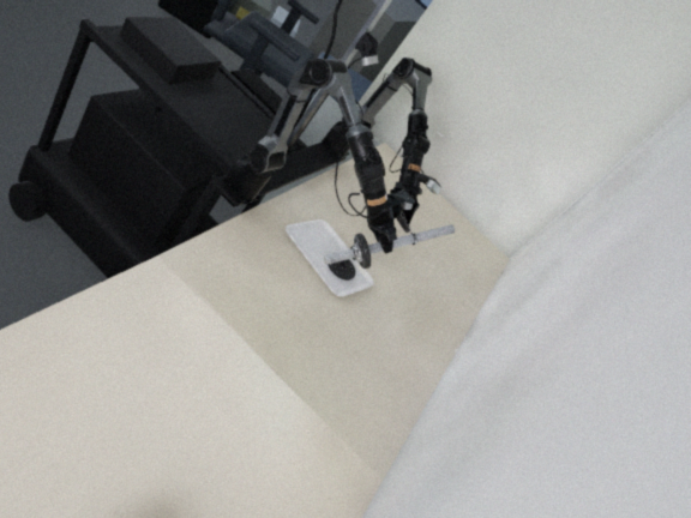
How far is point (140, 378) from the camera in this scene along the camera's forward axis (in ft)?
3.650

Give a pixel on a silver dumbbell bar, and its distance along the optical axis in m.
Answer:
(440, 230), 1.598 m

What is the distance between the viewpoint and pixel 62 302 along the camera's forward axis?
111.9 centimetres

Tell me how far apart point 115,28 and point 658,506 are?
1.939m

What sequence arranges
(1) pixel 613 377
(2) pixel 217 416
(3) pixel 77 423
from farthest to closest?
(2) pixel 217 416 > (3) pixel 77 423 > (1) pixel 613 377

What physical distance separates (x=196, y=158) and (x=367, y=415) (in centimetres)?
113.6

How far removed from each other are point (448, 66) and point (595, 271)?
4.307 feet

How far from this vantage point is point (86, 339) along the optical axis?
3.600 ft

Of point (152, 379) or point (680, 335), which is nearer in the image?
point (680, 335)

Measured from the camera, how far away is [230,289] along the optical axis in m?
1.417

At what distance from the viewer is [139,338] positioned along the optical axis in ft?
3.837

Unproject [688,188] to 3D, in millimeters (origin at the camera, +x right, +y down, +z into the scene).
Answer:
(674, -139, 1238)

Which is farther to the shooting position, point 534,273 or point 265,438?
point 534,273

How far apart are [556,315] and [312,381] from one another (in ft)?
1.782

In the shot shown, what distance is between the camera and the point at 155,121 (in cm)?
208.4

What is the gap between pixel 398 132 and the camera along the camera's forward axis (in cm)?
252.4

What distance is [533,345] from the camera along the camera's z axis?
1226 millimetres

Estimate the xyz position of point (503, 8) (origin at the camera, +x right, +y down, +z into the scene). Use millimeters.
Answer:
(564, -899, 2205)

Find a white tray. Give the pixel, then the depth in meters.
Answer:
(319, 239), 1.775 meters
